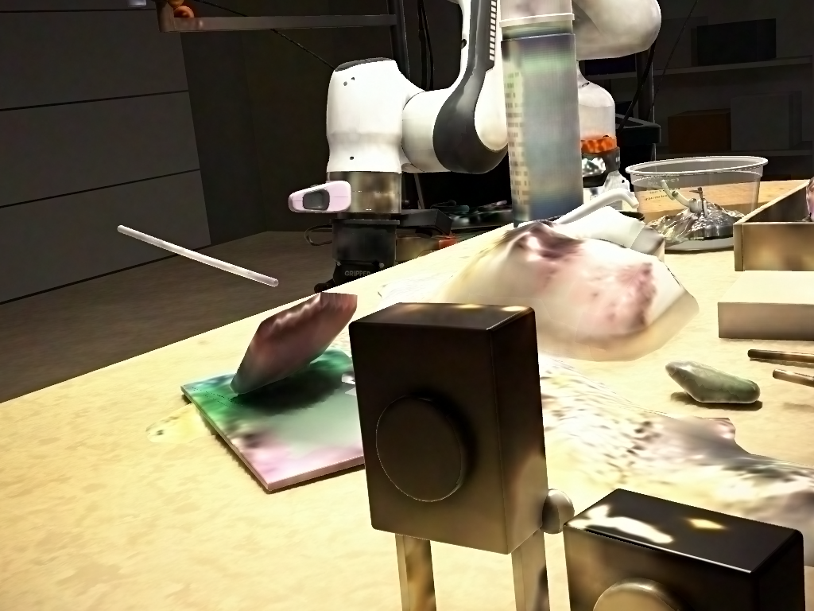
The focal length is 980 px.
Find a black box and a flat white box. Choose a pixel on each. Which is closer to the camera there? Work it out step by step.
Black box: at (473, 419), depth ~ 22.6 cm
Flat white box: at (753, 299), depth ~ 56.6 cm
Comparison: 22.6 < 56.6
Closer to the camera: black box
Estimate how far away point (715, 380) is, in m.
0.462
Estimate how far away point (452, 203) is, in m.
1.779
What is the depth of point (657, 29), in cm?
149.4
